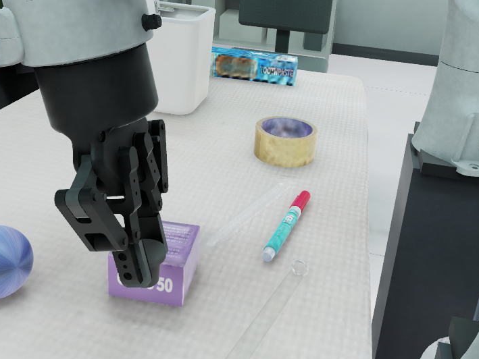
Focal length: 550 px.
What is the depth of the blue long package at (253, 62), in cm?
123.3
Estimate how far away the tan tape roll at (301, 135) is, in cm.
79.0
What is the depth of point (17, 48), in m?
0.34
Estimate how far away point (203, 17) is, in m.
0.91
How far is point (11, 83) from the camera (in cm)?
36.9
